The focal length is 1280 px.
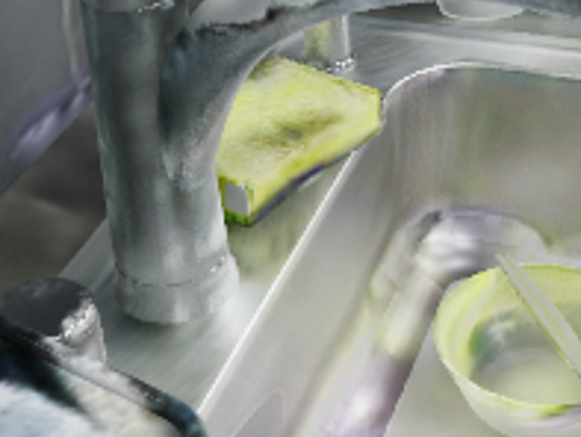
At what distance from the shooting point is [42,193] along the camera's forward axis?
659mm

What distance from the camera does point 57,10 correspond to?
68.2 cm

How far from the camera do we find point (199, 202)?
54.2cm

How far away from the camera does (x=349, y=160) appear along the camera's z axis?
66.3 cm

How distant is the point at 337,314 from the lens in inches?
27.19

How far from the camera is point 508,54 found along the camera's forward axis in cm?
74.4

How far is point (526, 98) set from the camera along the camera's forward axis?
2.427ft

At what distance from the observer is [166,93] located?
1.648 ft
